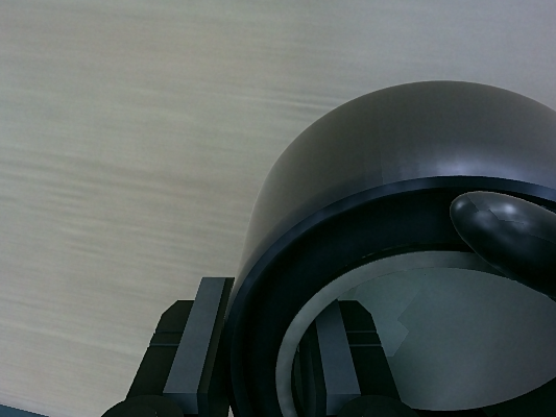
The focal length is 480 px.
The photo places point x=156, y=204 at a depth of 0.21 meters.
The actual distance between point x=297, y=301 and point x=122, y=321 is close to 0.18 meters.
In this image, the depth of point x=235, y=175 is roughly 0.19 meters.
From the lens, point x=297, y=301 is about 0.08 meters away.
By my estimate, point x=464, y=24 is 0.16 meters from the camera.
